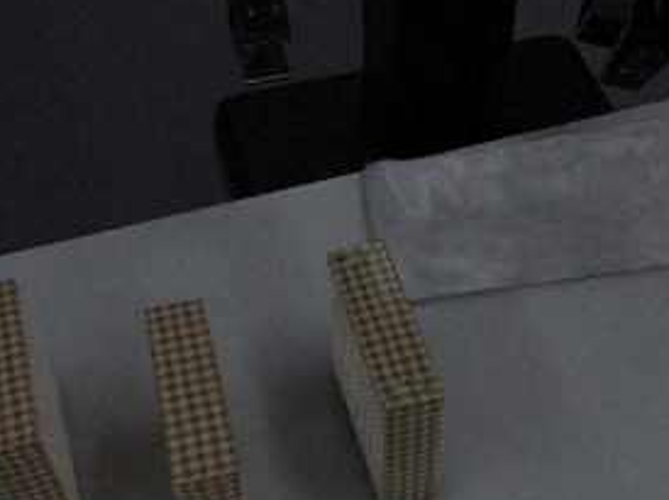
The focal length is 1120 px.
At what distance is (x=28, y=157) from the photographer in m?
1.932

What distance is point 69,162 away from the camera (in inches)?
75.59

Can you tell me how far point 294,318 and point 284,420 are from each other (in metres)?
0.073

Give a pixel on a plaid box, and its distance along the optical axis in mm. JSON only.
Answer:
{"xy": [382, 376], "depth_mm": 520}

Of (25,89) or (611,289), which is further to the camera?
(25,89)

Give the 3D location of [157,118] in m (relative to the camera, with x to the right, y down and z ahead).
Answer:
(-0.312, -0.231, 1.985)

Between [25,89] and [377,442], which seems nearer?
[377,442]

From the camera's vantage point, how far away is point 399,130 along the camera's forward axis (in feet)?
4.723

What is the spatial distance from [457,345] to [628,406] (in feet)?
0.336

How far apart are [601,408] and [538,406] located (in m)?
0.035

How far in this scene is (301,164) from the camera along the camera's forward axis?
1.572 meters

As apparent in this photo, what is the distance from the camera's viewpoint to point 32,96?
2.038m

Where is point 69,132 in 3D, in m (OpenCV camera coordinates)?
(-0.463, -0.204, 1.969)

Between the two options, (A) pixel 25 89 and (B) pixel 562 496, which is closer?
(B) pixel 562 496

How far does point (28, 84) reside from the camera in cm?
206.1

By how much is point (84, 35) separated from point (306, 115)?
0.705 meters

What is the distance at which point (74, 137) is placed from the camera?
196.0 centimetres

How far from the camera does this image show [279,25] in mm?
616
